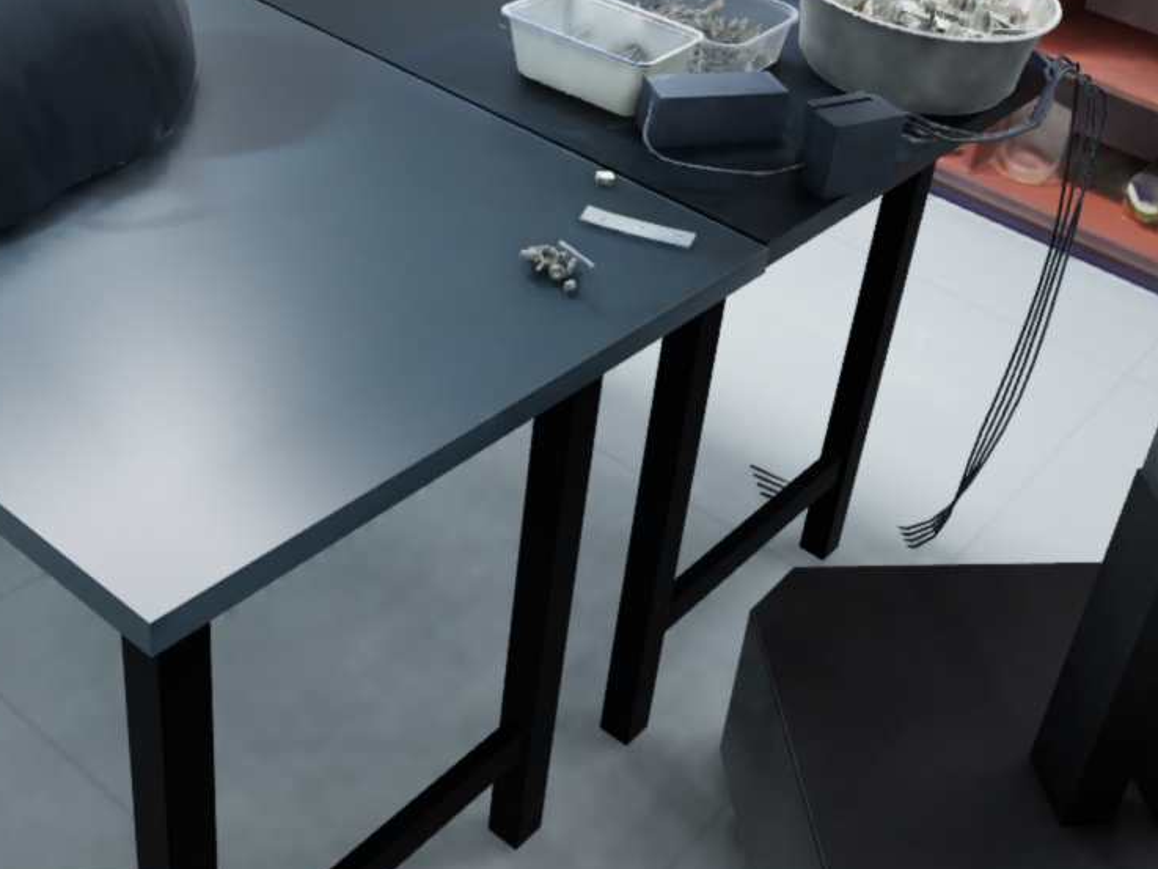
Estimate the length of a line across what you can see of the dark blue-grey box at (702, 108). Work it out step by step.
Real size ≈ 13.5 cm
Edges: (638, 111), (787, 106)
Apparent size = sqrt((787 - 638)^2 + (111 - 106)^2) = 149 px
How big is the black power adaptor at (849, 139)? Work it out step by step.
Real size ≈ 9.6 cm
Edges: (838, 196), (859, 91)
Apparent size = sqrt((859 - 838)^2 + (196 - 91)^2) = 107 px
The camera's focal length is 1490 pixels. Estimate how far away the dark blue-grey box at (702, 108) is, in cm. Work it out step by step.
Depth = focal length * real size / apparent size = 1490 * 13.5 / 149 = 135.0 cm
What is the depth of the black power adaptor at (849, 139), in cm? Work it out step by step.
Depth = focal length * real size / apparent size = 1490 * 9.6 / 107 = 133.7 cm
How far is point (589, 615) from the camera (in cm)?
183.6
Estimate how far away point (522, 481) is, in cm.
203.2
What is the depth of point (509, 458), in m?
2.07
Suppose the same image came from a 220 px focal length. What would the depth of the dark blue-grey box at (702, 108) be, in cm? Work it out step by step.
Depth = focal length * real size / apparent size = 220 * 13.5 / 149 = 19.9 cm
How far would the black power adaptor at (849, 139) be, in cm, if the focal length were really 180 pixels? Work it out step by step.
Depth = focal length * real size / apparent size = 180 * 9.6 / 107 = 16.1 cm
